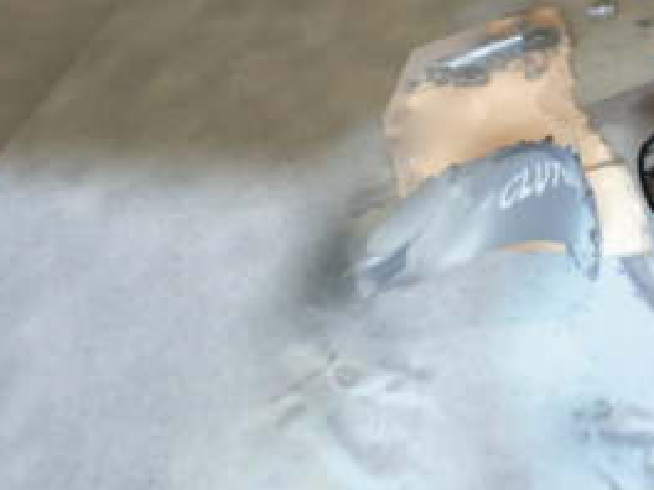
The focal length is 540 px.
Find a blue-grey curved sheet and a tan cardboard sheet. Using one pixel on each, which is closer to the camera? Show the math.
Blue-grey curved sheet: pixel (452, 226), depth ≈ 74.8 cm
Tan cardboard sheet: pixel (424, 142), depth ≈ 96.3 cm
Depths: 74.8 < 96.3
Closer: blue-grey curved sheet
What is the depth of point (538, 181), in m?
0.714
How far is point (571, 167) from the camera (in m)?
0.723
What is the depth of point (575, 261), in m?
0.735
